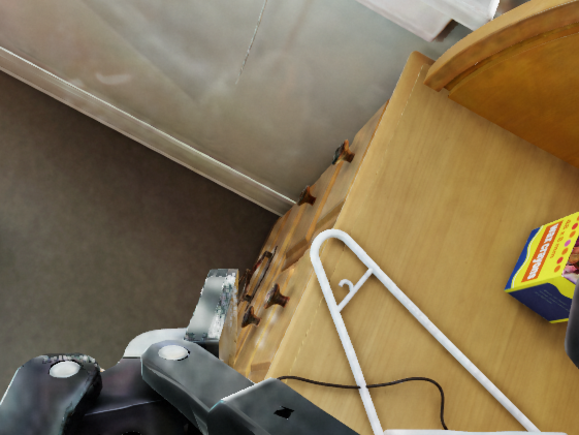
What's the as-the-crow-flies distance from pixel (403, 14) to the white clothes hanger at pixel (349, 346), in cm?
34.1cm
The white clothes hanger at pixel (349, 346) closer than 100cm to the lens?
yes
Say the depth of pixel (296, 279). (in cm)
67.1cm
Which is closer: pixel (66, 386), pixel (568, 115)?
pixel (66, 386)
What's the length of the vector from pixel (296, 279) to pixel (315, 279), in cm?
11.2cm
how far away is pixel (478, 288) from the camera in this shot
(in cm)
59.0cm
Estimate how far pixel (300, 294) lies from pixel (478, 288) in the physical scene. (in cm)
16.7cm
dist pixel (568, 115) to pixel (66, 386), in cm?
57.8cm
